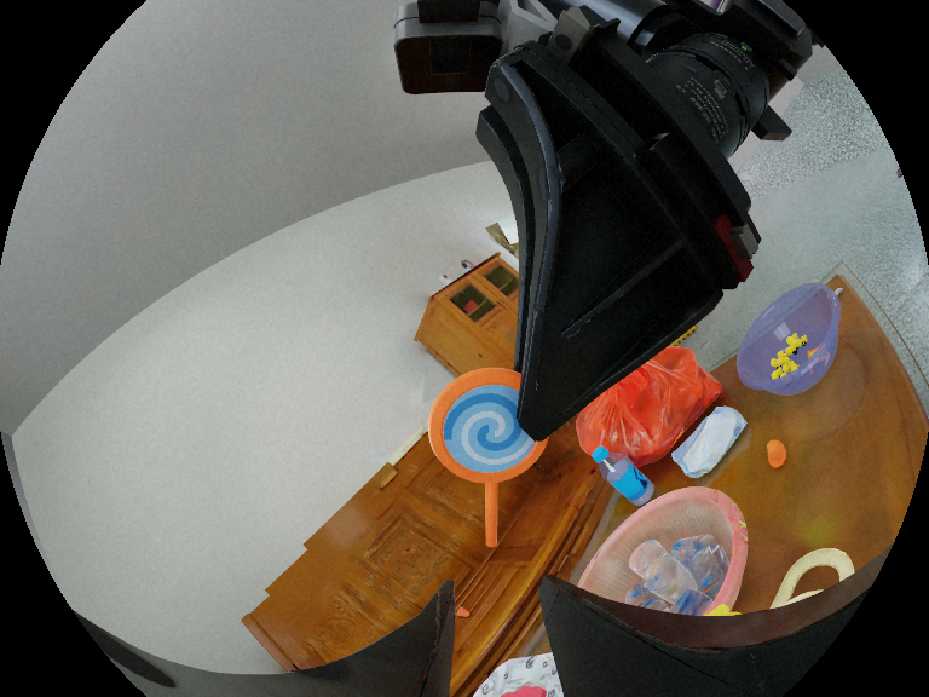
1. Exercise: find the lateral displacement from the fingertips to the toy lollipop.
Taken left-right from the claw, the toy lollipop is located 0.9 cm left.
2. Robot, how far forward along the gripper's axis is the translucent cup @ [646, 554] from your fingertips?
Only counting the approach direction, the translucent cup @ [646, 554] is forward of the fingertip plane by 19.8 cm.
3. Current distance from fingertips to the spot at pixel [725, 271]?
Measured at the fingertips, my distance to the spot at pixel [725, 271] is 12.0 cm.
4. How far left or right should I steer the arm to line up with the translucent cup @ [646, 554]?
The horizontal offset in the image from the tool tip to the translucent cup @ [646, 554] is 25.4 cm right.
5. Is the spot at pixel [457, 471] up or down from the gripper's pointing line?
In the gripper's frame, the vertical direction toward the spot at pixel [457, 471] is up.
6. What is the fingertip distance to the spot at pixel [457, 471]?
The Euclidean distance from the gripper fingertips to the spot at pixel [457, 471] is 3.9 cm.
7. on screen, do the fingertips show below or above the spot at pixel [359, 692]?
In the photo, the fingertips are above the spot at pixel [359, 692].
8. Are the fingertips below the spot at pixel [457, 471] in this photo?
Yes.
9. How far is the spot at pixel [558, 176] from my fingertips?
The gap between the jaw tips and the spot at pixel [558, 176] is about 12.2 cm.
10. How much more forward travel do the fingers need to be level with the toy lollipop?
Counting only the direction the gripper points, the toy lollipop is ahead of the jaw tips by 2.9 cm.
